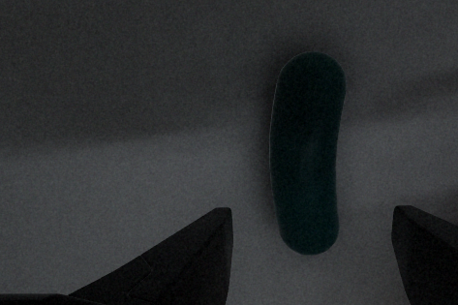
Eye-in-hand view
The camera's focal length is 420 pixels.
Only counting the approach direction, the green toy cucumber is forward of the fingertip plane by 3.0 cm.
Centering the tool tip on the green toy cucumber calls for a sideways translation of 0.2 cm left.
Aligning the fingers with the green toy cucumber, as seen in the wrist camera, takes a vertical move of 1.4 cm up.
